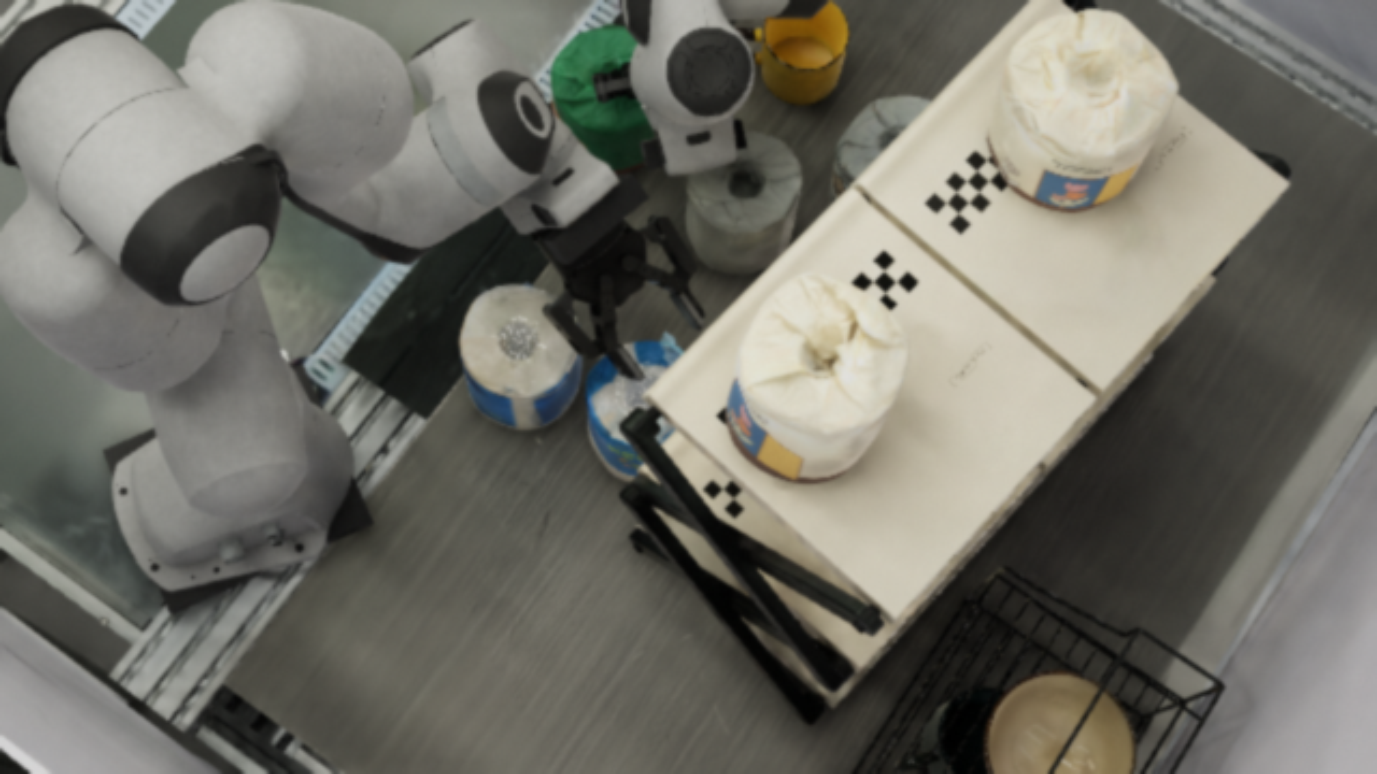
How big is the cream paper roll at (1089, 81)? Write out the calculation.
Actual span ≈ 15.5 cm
Opposite edges: (1026, 199), (1124, 17)
Span in the image = √((1124 − 1026)² + (199 − 17)²) = 207 px
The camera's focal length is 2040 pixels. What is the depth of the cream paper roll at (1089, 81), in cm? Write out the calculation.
Depth = focal length × actual span ÷ span in the image = 2040 × 15.5 ÷ 207 = 152.8 cm
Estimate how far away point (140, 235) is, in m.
1.242
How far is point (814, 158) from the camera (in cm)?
204.2
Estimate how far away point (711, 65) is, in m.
1.616
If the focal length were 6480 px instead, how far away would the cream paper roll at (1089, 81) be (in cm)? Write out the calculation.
Depth = focal length × actual span ÷ span in the image = 6480 × 15.5 ÷ 207 = 485.2 cm
